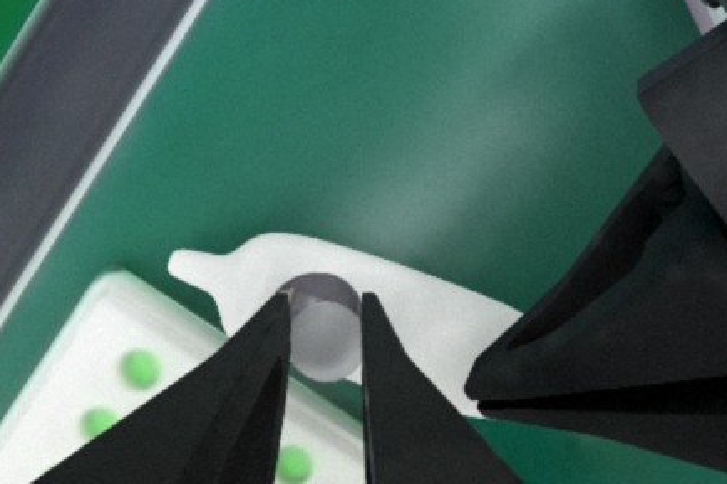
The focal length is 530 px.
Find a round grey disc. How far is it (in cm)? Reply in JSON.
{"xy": [335, 352], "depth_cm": 13.1}
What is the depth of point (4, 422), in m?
0.160
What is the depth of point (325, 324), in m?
0.130
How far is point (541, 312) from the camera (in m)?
0.131
